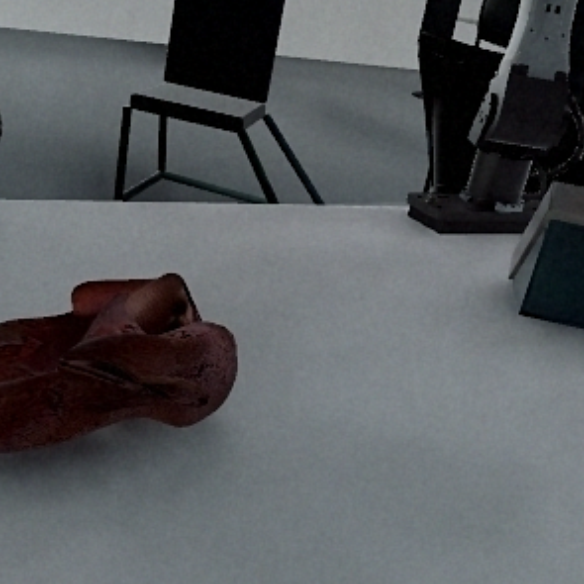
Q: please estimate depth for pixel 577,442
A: 19.6 inches
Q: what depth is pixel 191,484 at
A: 15.3 inches
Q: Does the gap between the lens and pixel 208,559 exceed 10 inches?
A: yes
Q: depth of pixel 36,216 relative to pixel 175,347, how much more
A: 13.3 inches
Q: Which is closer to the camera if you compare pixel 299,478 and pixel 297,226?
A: pixel 299,478
